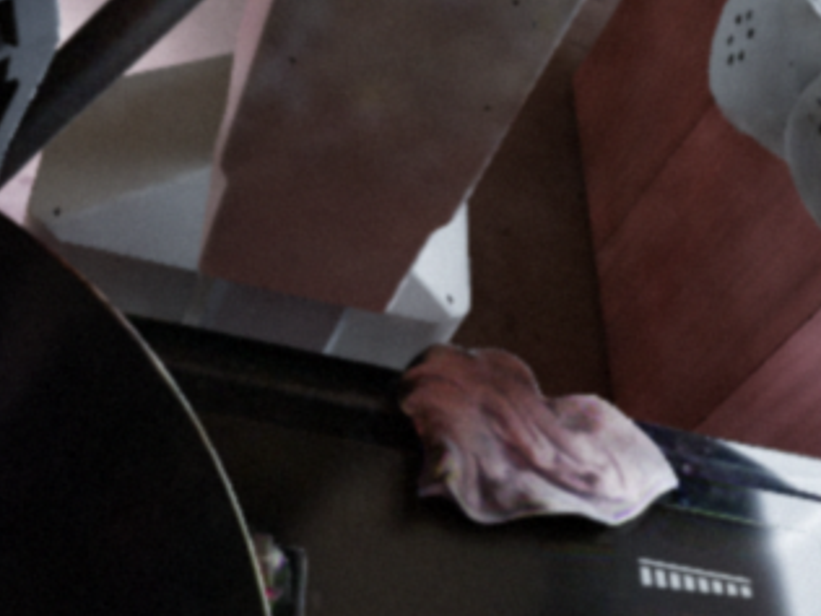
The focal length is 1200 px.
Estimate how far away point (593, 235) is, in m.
1.909
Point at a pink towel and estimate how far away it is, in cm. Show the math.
Location: (601, 458)
Edges: (397, 395), (647, 504)
Size in the image = √((647 − 397)² + (504 − 395)²) = 273 px
Actual size ≈ 14.6 cm
Depth = focal length × actual size / size in the image = 1200 × 14.6 / 273 = 64.2 cm
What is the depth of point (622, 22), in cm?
198.5
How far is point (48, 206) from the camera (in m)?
1.227
